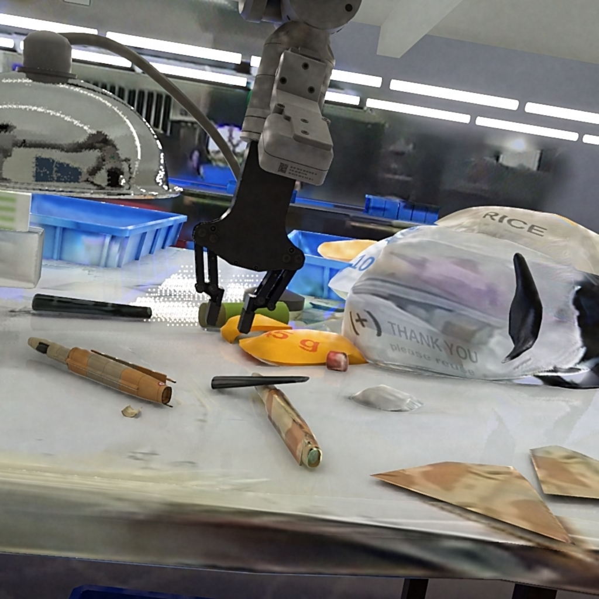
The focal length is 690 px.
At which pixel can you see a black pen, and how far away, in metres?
(239, 383), 0.562 metres

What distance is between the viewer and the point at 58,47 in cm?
59.9

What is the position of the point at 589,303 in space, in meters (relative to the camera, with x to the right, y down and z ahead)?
(0.356, 0.005, 0.846)

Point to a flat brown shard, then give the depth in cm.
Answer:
(526, 505), 42.0 cm

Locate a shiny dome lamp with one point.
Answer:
(57, 108)

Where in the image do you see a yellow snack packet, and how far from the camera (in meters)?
(296,344), 0.698 meters

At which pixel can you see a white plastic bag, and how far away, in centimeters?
(396, 322), 73.4 centimeters

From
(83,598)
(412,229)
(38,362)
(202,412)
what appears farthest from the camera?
(83,598)

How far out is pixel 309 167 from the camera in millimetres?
419

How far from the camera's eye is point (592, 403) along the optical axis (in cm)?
71.0

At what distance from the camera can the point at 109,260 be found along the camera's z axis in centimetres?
110.1

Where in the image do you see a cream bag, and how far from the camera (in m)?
(578, 244), 0.927 m

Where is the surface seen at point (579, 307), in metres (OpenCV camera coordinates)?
(0.342, 0.010, 0.840)

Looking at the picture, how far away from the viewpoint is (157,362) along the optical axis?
24.74 inches

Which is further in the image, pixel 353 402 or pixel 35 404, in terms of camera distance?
pixel 353 402

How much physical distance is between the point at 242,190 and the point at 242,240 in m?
0.038

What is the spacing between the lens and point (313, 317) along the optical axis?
3.109ft

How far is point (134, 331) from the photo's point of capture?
0.731 meters

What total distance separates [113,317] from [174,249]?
2.338 ft

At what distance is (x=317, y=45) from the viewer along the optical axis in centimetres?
51.3

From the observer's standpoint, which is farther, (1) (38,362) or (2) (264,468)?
(1) (38,362)

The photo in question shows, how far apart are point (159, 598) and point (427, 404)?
662 millimetres

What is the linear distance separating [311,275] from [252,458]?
684 millimetres
